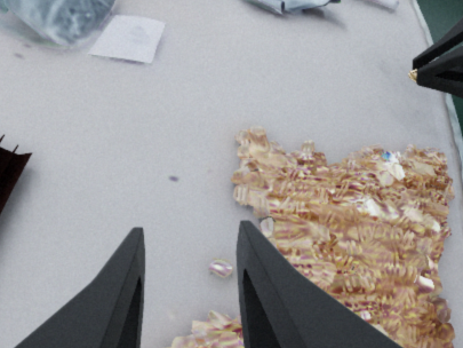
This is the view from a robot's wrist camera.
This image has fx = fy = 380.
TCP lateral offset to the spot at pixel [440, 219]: right: 17.7 cm
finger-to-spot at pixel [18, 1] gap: 28.3 cm
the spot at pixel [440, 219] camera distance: 22.5 cm
